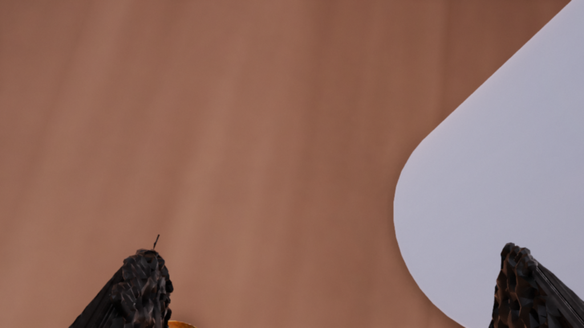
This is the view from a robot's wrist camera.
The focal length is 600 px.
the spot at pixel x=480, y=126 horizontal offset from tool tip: 0.048 metres to the right
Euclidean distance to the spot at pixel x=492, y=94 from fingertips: 0.093 metres
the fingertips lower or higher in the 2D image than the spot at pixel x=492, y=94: lower
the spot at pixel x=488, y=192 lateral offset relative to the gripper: 0.048 metres to the right
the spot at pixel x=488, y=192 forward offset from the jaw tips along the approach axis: 0.053 metres
